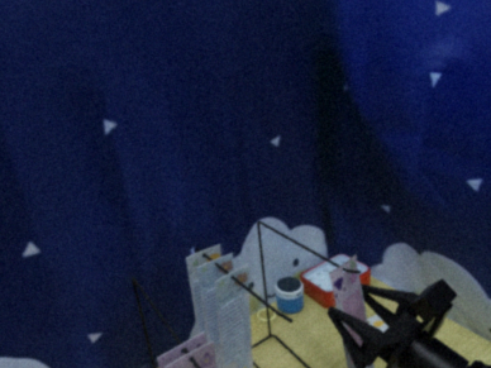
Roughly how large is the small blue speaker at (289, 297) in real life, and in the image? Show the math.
Actual span ≈ 7.9 cm
Endpoints: (289, 276), (289, 314)
Span in pixels = 314 - 276 = 38 px
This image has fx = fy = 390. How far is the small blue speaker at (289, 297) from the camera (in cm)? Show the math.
Depth = focal length * actual span / span in pixels = 390 * 7.9 / 38 = 81.1 cm
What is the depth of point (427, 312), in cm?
42.1
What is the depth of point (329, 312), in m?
0.525
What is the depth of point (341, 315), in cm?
50.5
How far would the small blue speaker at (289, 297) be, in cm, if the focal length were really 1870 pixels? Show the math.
Depth = focal length * actual span / span in pixels = 1870 * 7.9 / 38 = 388.8 cm
